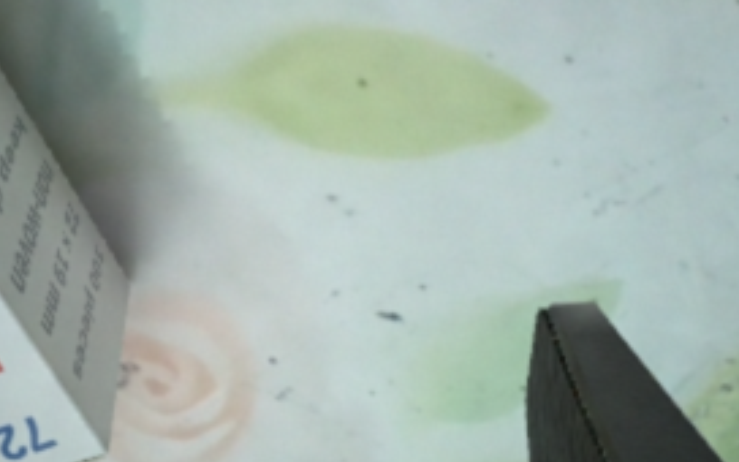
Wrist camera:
Query: Determine whether the point at [637, 387] or the point at [520, 409] is closer to the camera.
Result: point at [637, 387]
Query: Work out how much farther the point at [422, 411] lies from the camera than the point at [612, 88] does. Answer in mm. Number only.
Result: 39
Query: What's the camera depth reading for the point at [297, 400], in mm? Number only.
Result: 254
Query: What depth does the camera see the point at [471, 235] at, in mm? Number only.
Result: 235
